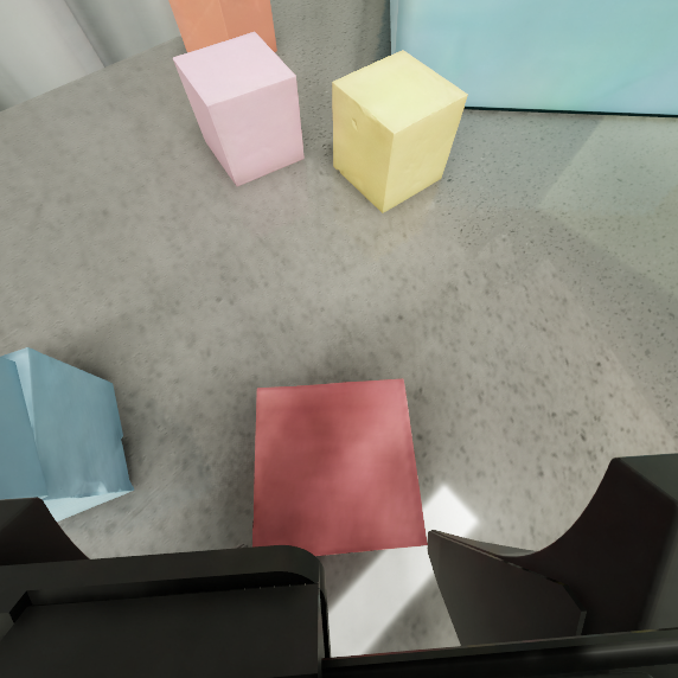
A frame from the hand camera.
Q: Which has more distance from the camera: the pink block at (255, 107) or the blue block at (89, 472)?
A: pink block
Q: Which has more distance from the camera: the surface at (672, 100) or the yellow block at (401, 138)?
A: surface at (672, 100)
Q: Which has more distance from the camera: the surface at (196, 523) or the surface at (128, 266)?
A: surface at (128, 266)
